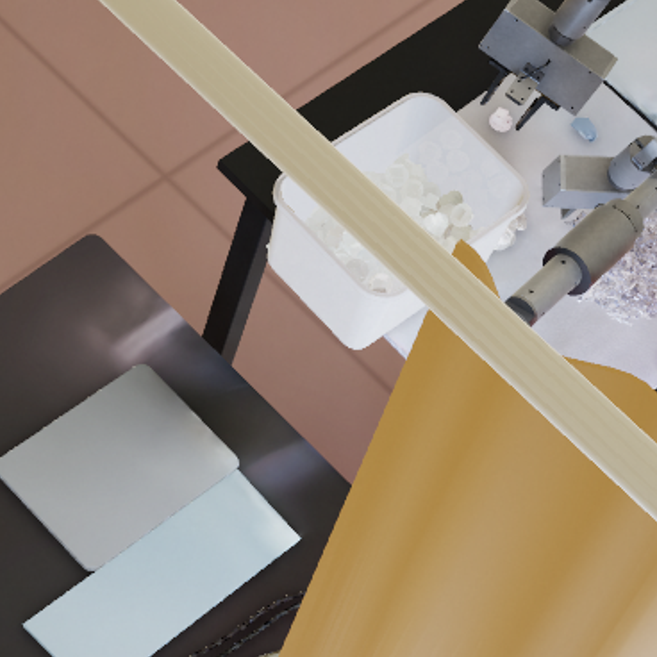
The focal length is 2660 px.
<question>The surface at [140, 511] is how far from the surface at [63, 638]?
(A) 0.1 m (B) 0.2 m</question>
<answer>B</answer>
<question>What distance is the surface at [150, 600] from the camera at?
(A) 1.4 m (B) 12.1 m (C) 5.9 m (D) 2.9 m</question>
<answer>D</answer>
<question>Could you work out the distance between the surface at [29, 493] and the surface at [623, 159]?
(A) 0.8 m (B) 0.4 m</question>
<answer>A</answer>
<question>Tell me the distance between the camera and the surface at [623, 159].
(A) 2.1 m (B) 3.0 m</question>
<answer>B</answer>
